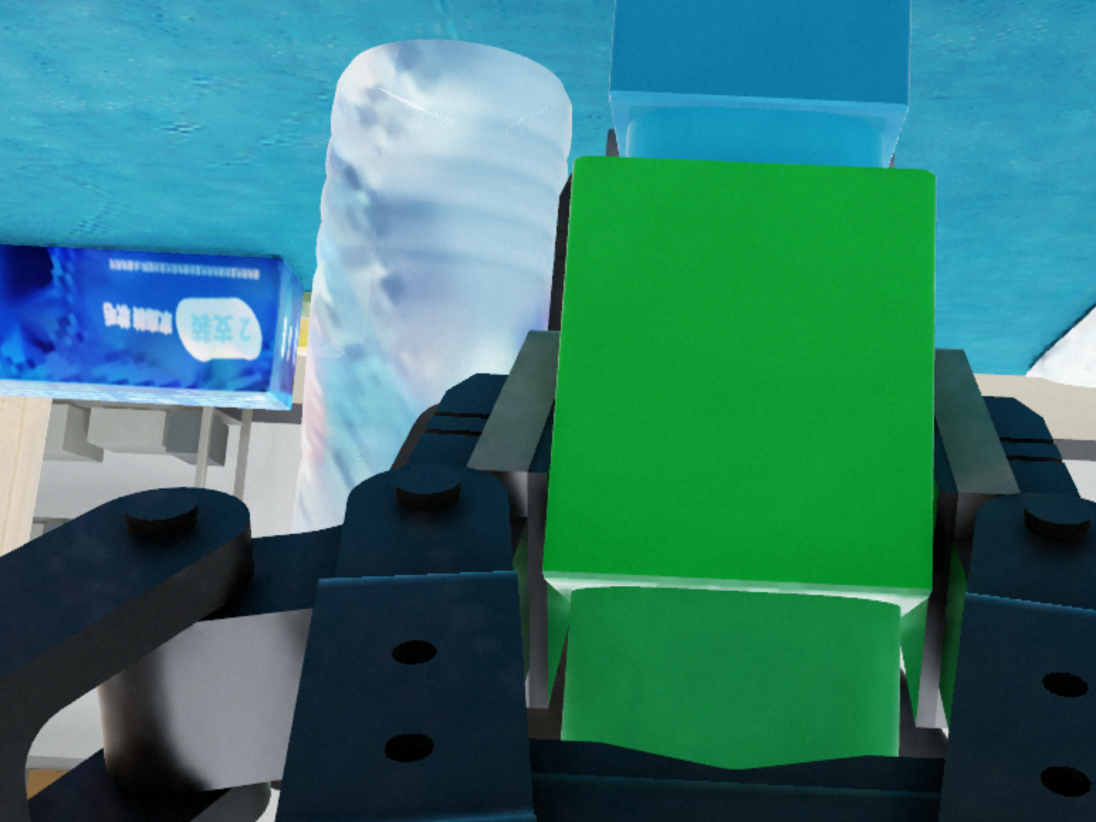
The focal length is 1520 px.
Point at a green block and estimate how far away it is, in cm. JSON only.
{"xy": [817, 361], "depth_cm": 12.4}
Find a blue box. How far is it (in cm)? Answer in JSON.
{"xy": [230, 341], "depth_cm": 61.3}
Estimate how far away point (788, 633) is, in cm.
12.0
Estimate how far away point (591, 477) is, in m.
0.121
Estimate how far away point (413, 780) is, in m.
0.074
